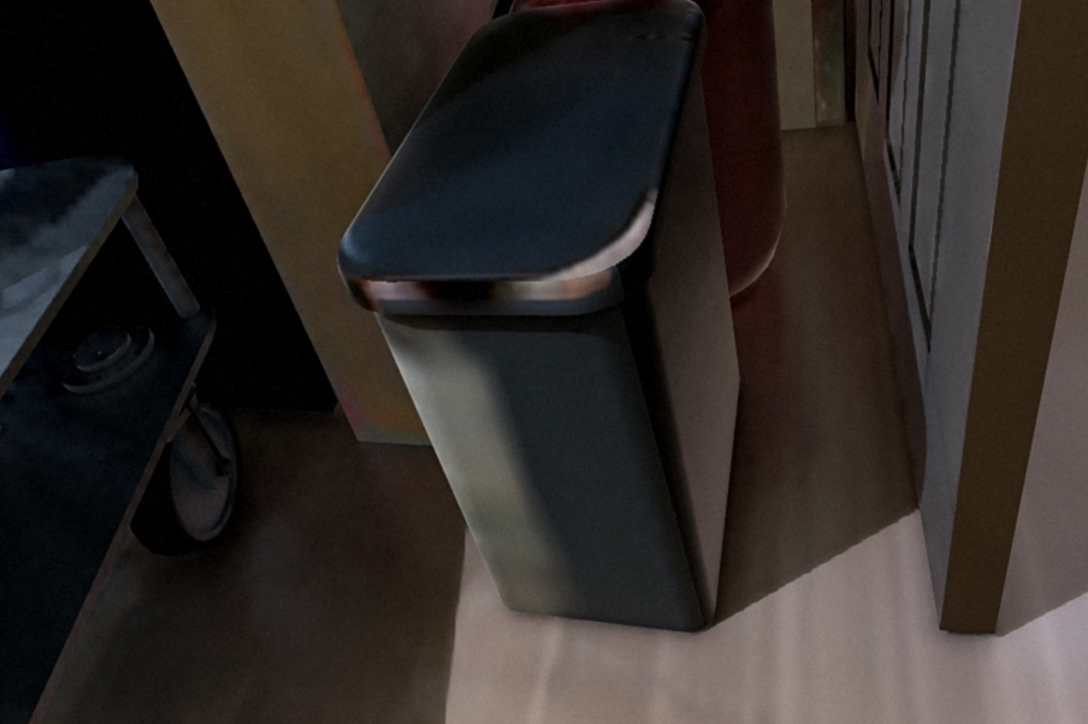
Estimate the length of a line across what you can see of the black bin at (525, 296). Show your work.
Actual size ≈ 52.2 cm
Edges: (509, 13), (566, 617)
Size in the image = √((566 − 509)² + (617 − 13)²) = 607 px
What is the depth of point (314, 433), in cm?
110.3
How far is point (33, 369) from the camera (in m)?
0.877
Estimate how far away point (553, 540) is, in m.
0.749
